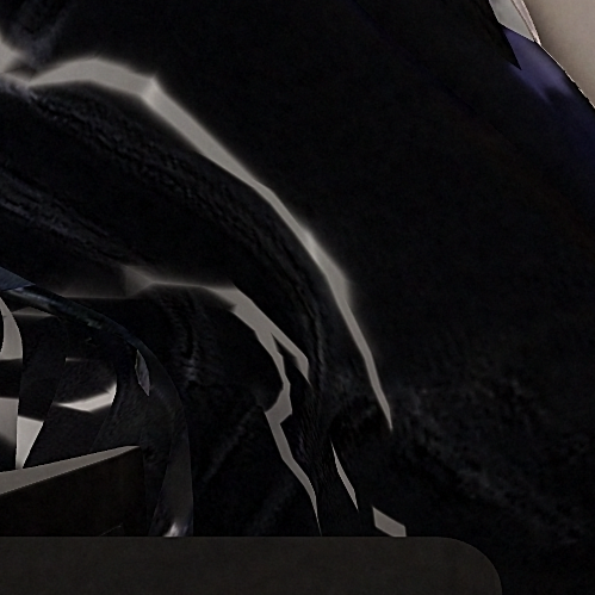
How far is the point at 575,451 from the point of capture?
20.1 centimetres

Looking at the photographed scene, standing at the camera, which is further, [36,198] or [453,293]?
[36,198]

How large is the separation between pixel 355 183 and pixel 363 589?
9.5 cm

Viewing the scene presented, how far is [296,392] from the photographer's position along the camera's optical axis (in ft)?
0.673

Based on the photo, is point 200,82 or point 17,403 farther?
point 17,403

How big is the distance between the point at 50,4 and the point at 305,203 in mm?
60

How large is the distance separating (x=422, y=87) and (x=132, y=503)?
0.076 m

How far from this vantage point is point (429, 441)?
7.78 inches

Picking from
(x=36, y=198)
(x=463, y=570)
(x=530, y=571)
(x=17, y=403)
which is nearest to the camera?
(x=463, y=570)

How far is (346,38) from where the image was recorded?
21.7 centimetres

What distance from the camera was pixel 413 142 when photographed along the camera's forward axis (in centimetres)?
20.8

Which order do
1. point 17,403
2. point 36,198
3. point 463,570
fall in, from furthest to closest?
point 17,403
point 36,198
point 463,570

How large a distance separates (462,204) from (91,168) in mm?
59

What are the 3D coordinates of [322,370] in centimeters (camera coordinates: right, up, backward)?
(0.4, -1.0, -20.1)

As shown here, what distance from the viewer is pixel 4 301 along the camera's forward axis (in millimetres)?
270

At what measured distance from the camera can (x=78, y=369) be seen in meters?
0.260

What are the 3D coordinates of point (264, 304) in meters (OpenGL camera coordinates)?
(-0.005, -0.001, -0.207)

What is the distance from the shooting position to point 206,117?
21.4 centimetres

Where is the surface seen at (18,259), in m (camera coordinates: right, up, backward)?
(-0.044, 0.006, -0.225)

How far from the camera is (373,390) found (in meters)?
0.199

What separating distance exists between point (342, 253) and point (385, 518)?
39 mm

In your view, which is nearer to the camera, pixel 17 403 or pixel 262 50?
pixel 262 50

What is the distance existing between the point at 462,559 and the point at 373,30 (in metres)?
0.114
